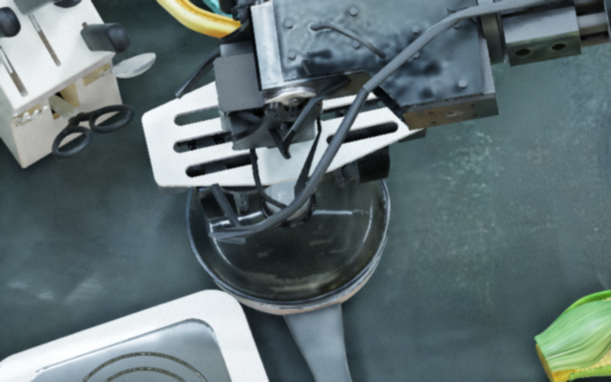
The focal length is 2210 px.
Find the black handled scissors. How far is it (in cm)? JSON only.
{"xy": [62, 108], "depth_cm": 133.2}
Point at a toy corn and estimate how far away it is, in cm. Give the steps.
Pixel: (562, 341)
Opposite edges: (568, 311), (595, 363)
Apparent size = √((595 - 568)² + (363 - 311)²) = 59 px
Physical size ≈ 3.4 cm
Depth = focal length × physical size / apparent size = 2210 × 3.4 / 59 = 127.4 cm
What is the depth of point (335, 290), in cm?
128.3
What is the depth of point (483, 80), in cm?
104.3
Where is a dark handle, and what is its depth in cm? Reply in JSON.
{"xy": [96, 37], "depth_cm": 124.2}
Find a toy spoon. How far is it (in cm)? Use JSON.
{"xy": [130, 68], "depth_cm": 130.2}
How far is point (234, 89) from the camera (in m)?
1.108
